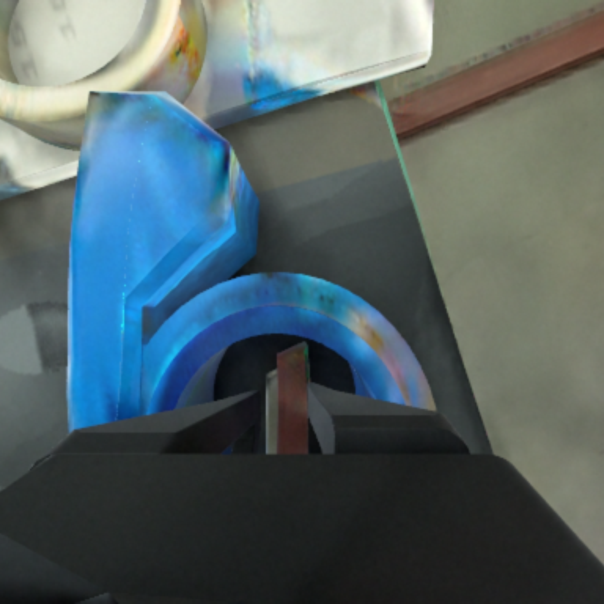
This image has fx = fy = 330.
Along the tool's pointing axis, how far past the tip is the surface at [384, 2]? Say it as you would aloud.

Fifty millimetres

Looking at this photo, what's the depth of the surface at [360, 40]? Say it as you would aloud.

One hundred forty-two millimetres

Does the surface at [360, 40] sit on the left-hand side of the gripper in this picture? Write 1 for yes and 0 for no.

0

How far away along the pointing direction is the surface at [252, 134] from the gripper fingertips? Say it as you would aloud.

Forty-seven millimetres

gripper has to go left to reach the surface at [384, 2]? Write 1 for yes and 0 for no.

0

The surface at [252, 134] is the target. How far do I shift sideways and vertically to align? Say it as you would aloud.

Left sixteen millimetres, up one hundred eight millimetres

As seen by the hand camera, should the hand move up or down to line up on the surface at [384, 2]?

Up

